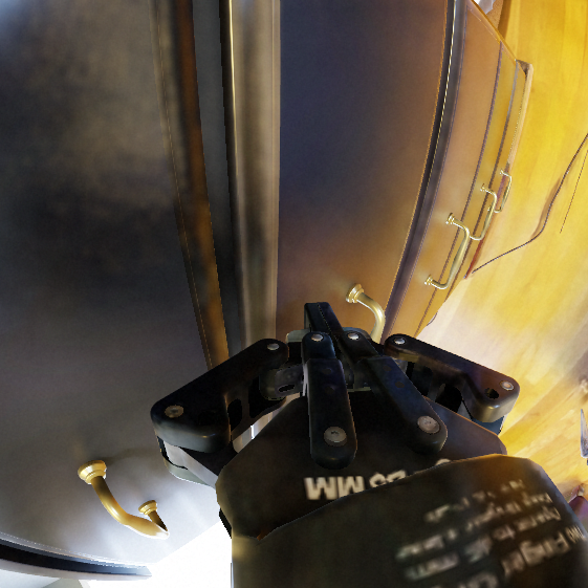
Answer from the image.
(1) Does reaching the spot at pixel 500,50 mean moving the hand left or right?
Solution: right
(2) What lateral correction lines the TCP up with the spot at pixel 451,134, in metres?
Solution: right: 0.138
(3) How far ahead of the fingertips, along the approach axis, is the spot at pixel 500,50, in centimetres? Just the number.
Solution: 18.2
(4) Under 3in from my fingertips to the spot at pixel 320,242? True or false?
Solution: True.
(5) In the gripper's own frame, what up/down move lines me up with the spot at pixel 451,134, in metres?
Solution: up: 0.126
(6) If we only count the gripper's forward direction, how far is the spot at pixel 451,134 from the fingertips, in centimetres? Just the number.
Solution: 10.1
